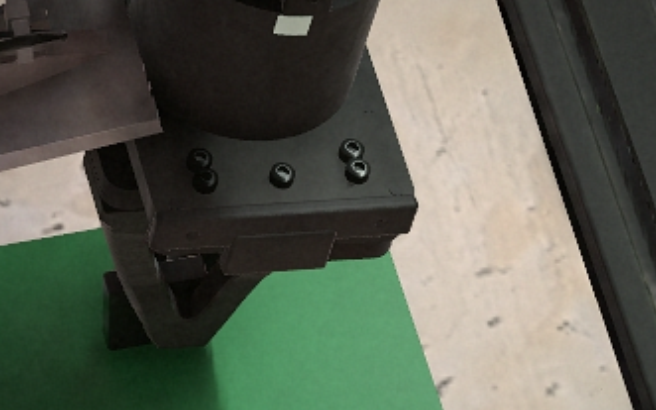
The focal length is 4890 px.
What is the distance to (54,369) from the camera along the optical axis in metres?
1.246

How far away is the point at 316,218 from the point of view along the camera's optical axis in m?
1.145

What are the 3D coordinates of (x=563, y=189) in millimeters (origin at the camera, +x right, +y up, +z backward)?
(68, 5, -1411)

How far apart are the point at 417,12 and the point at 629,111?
7.2 cm

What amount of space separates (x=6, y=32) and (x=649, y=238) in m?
0.310

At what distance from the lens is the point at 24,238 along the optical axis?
137.6 centimetres

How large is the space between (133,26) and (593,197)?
0.877 feet

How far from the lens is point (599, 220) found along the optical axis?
4.545 feet

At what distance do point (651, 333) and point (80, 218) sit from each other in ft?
0.540

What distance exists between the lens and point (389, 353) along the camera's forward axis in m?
1.253

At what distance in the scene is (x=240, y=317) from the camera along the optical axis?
125.8 cm

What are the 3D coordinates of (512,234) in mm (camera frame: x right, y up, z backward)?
(52, -8, -1383)

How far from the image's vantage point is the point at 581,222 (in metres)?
1.394

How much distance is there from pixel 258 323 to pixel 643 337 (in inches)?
5.75

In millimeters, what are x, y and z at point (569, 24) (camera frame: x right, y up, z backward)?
(71, 53, -1445)

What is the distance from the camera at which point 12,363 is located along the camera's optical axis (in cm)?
124.6

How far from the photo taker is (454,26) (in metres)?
1.434
